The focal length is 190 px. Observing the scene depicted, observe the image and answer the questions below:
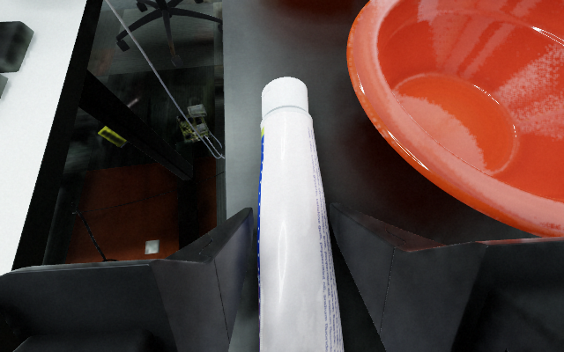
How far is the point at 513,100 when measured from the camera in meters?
0.141

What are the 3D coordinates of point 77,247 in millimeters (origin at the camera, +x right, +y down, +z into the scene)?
(-847, 298, 792)

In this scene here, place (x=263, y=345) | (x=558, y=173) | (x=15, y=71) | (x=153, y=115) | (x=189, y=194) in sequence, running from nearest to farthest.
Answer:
(x=263, y=345) < (x=558, y=173) < (x=15, y=71) < (x=189, y=194) < (x=153, y=115)

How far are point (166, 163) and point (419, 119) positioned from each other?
755mm

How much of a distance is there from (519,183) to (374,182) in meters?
0.077

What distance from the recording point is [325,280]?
3.25 inches

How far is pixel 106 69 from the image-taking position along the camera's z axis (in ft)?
3.708

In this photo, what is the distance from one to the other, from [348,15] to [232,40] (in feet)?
0.384

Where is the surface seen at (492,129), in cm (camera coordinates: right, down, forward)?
(15.3, -3.4, 13.9)

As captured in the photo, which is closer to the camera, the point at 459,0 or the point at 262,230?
the point at 262,230

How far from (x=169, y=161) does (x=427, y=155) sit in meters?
0.763

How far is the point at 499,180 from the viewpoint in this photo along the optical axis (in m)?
0.074

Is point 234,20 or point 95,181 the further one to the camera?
point 95,181

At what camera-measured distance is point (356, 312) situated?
10.1 centimetres

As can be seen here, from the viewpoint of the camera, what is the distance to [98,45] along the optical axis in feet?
3.940

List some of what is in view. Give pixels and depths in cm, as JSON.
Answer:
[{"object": "toothpaste tube", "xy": [309, 268], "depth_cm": 7.9}]

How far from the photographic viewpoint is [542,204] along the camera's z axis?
71 millimetres

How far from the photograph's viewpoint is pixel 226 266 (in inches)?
2.52
